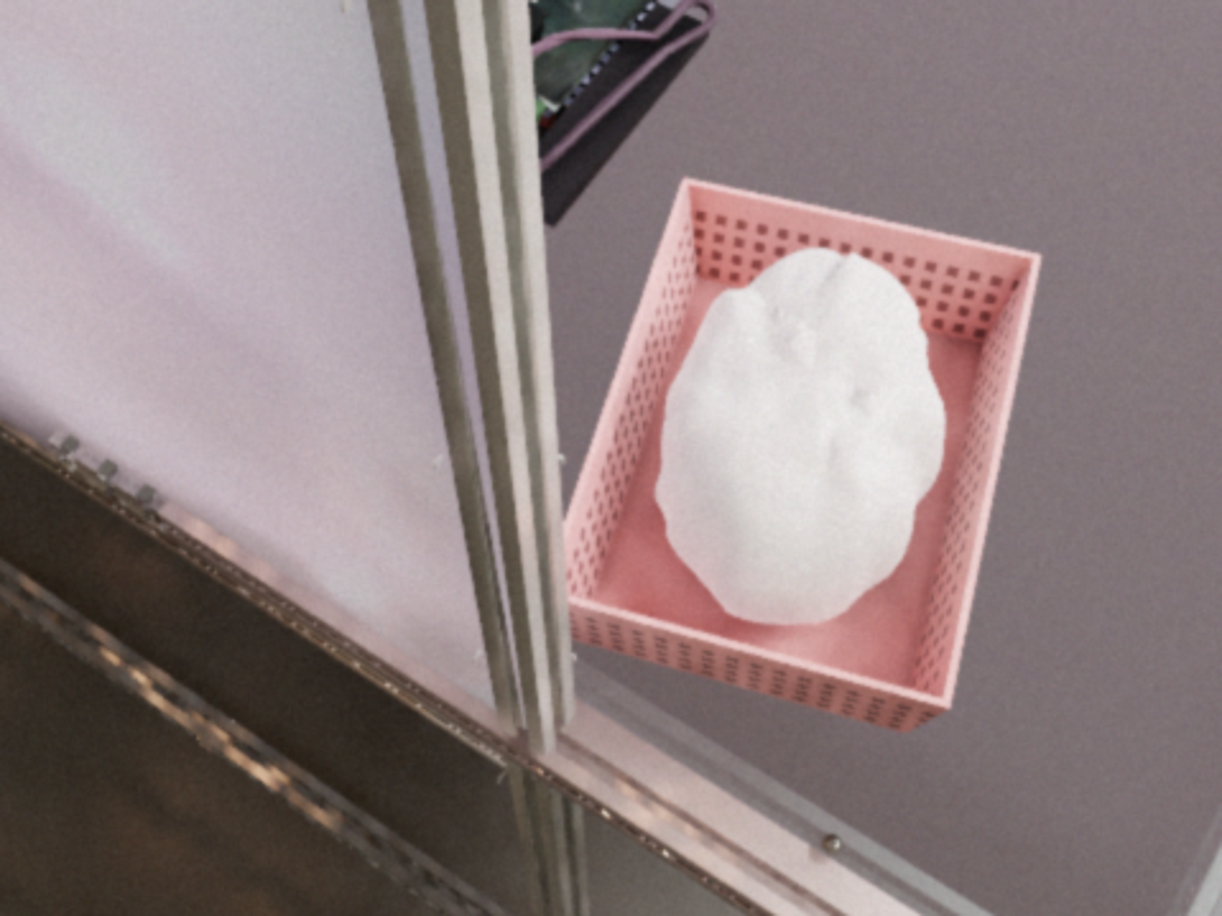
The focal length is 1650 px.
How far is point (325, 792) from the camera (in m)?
1.454
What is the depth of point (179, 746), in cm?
169.2
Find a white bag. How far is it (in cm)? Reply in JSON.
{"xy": [838, 432], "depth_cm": 79.5}
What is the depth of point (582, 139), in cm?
103.9
